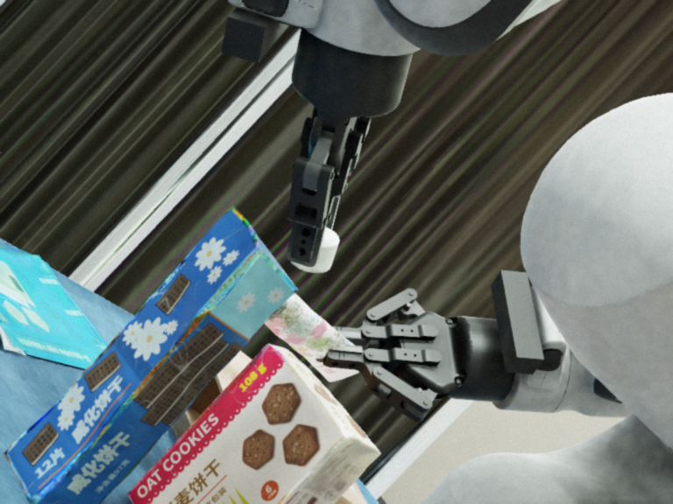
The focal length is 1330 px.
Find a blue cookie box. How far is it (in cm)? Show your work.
Pixel: (59, 448)
Edge pixels: (114, 338), (189, 407)
Size in the image = sqrt((189 - 114)^2 + (407 - 338)^2) = 102 px
True size ≈ 6.3 cm
Distance from the camera = focal length * true size / size in the image = 1330 * 6.3 / 102 = 82.1 cm
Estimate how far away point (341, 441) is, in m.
0.87
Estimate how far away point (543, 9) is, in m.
0.77
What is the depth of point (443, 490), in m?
0.53
